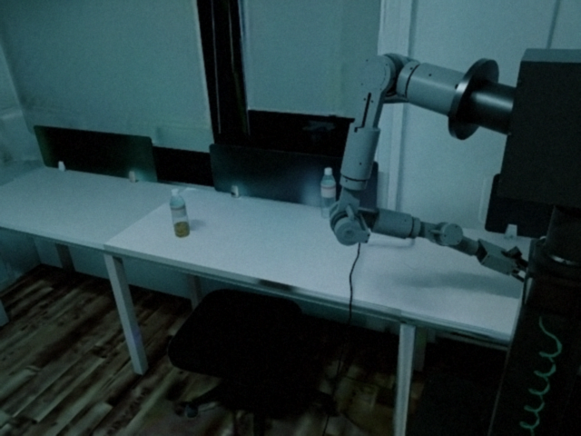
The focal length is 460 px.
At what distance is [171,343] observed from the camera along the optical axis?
179.0 cm

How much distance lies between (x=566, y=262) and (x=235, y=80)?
5.553 ft

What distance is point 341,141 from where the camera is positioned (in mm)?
2190

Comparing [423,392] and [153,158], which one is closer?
[423,392]

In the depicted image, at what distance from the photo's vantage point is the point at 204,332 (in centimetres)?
183.2

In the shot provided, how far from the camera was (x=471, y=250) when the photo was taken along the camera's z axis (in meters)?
1.30

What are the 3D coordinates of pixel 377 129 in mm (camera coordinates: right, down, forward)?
(201, -205, 1058)

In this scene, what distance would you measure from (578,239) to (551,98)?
0.973ft

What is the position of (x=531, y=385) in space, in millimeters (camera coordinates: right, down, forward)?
(567, 394, 1072)

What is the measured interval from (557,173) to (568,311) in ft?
1.05

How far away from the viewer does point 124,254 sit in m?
1.86

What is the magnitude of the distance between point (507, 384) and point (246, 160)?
4.563ft

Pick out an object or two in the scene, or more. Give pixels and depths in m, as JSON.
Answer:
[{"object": "black office chair", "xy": [233, 332], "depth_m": 1.833}, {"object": "dark desk divider", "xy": [122, 149], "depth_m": 2.365}, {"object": "clear water bottle", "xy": [325, 198], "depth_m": 1.909}]

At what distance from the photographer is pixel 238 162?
2109mm

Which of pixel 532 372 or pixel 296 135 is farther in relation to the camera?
pixel 296 135

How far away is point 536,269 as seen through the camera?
37.80 inches

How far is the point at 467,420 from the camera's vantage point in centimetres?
141.9
